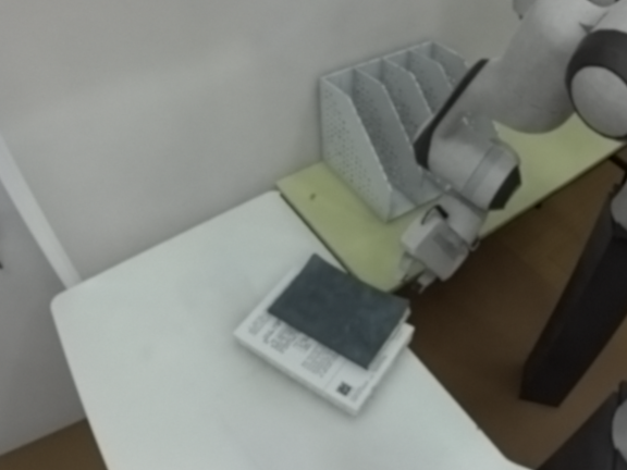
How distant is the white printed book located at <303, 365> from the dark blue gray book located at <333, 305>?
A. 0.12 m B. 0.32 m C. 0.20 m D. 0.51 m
A
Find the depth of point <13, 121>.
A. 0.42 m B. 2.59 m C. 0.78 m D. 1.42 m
C
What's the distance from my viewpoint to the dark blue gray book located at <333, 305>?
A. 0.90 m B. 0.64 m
A
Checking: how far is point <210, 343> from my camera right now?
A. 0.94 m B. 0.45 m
A
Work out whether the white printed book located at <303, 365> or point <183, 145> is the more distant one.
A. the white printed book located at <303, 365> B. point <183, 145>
B
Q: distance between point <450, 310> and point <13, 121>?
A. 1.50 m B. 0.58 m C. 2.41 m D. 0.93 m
A
